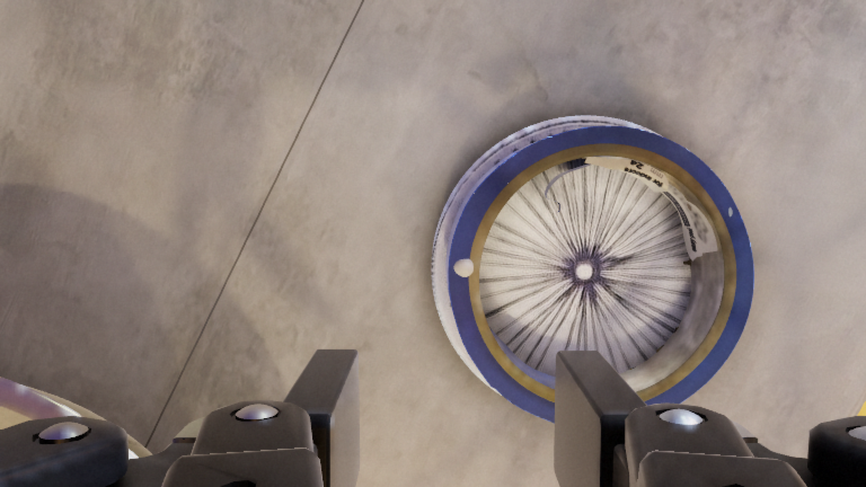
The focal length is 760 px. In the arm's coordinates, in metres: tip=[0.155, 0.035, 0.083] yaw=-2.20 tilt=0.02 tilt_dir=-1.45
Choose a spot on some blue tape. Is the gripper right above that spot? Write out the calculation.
Blue tape: at (687, 180)
Where the gripper would land: (440, 298)
Gap right in the picture ≈ 0.075 m
Gap up in the picture ≈ 0.040 m
Picture right, in the arm's axes = (cos(yaw), sin(yaw)) = (cos(-2.20), sin(-2.20)) = (-0.589, -0.808)
Picture up, in the arm's axes = (-sin(yaw), cos(yaw)) = (0.808, -0.589)
Move = gap right × picture right + gap up × picture up = 0.075 × (-0.589, -0.808) + 0.040 × (0.808, -0.589) = (-0.012, -0.084) m
Goal = tip + move = (0.155, 0.035) + (-0.012, -0.084) = (0.143, -0.049) m
Distance to move = √((-0.012)² + (-0.084)²) = 0.085 m
Lined up (within 0.02 m)? 0.085 ≥ 0.02, so no
